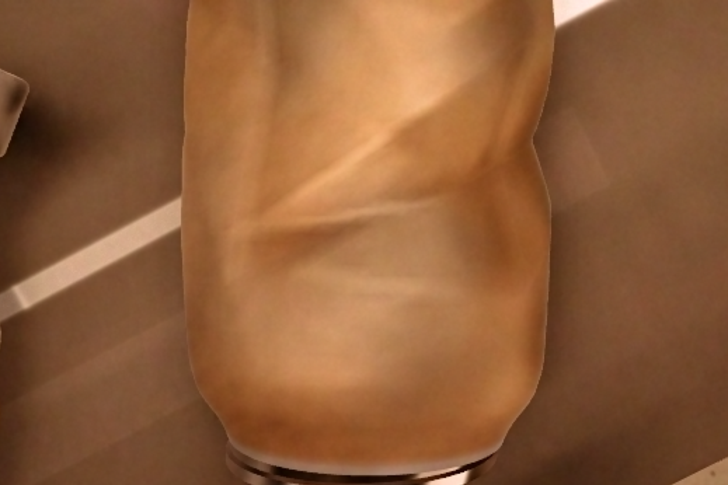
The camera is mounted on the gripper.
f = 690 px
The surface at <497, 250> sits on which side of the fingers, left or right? From what I can see, right.
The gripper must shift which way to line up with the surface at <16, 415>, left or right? Easy: left.
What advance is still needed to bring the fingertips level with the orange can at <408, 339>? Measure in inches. About 0.2 in, forward only.
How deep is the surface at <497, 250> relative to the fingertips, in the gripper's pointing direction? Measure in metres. About 0.021 m, forward only.
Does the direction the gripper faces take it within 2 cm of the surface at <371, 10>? no
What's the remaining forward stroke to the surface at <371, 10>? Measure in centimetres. Close to 2.9 cm.
